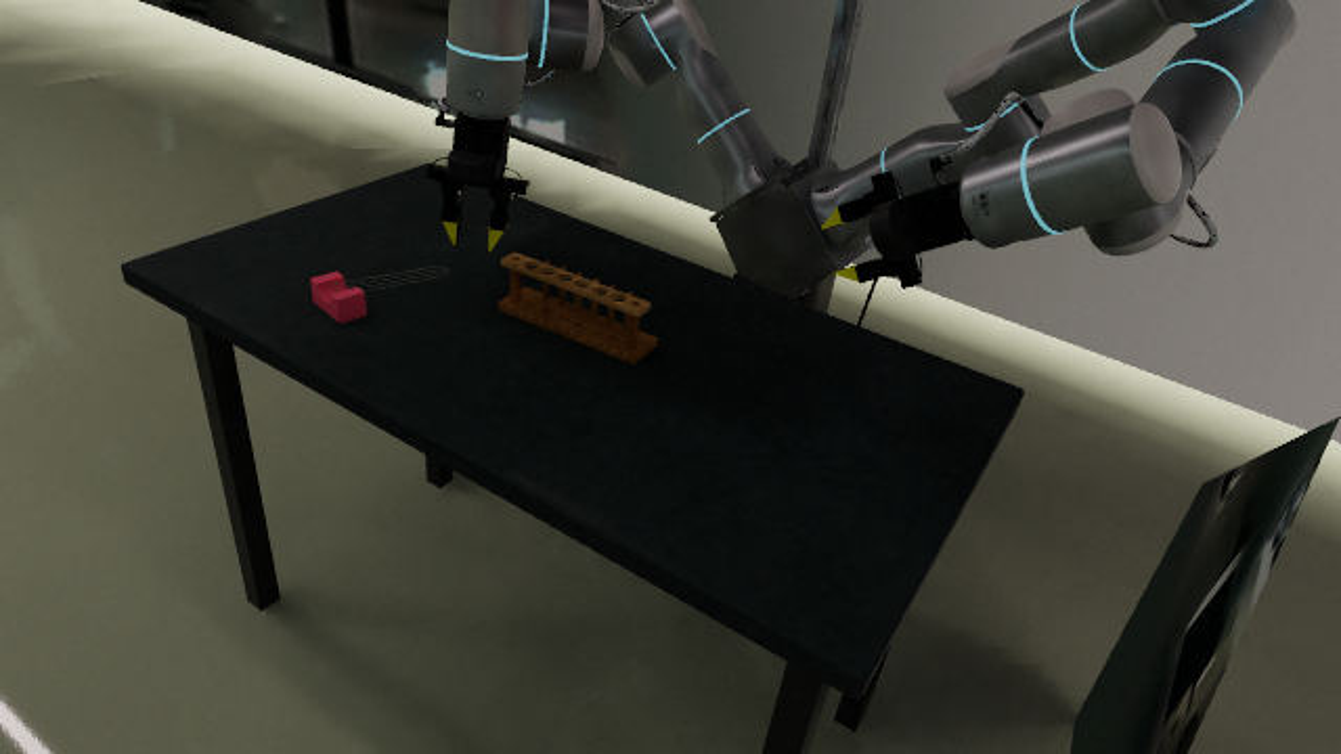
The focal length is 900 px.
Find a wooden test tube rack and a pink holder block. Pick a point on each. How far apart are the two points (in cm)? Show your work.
Wooden test tube rack: pixel (573, 327), depth ≈ 131.2 cm
Pink holder block: pixel (338, 306), depth ≈ 126.4 cm
Difference across the image ≈ 32.7 cm
Depth difference = 131.2 - 126.4 = 4.8 cm
Straight-line distance = √(difference across the image² + depth difference²) = √(32.7² + 4.8²) = 33.1 cm
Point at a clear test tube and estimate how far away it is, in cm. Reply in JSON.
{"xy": [359, 283], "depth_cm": 130.9}
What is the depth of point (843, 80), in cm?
170.6
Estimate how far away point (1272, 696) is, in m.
1.867
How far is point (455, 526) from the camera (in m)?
2.019
